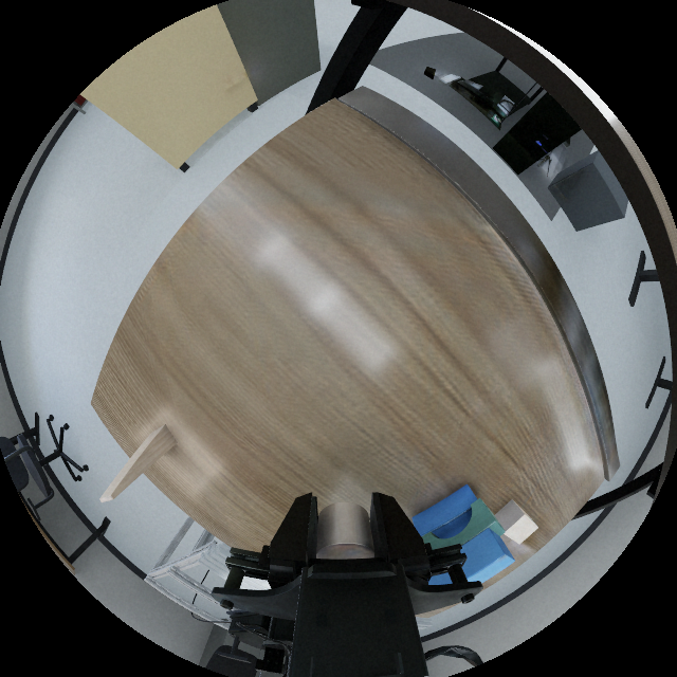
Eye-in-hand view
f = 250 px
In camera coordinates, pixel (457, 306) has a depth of 0.159 meters.
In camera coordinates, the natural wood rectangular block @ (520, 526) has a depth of 0.151 meters.
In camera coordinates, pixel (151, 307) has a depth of 0.162 meters.
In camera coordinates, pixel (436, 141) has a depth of 0.140 meters.
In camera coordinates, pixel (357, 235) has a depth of 0.155 meters.
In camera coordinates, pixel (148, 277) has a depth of 0.159 meters.
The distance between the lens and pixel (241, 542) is 0.187 meters.
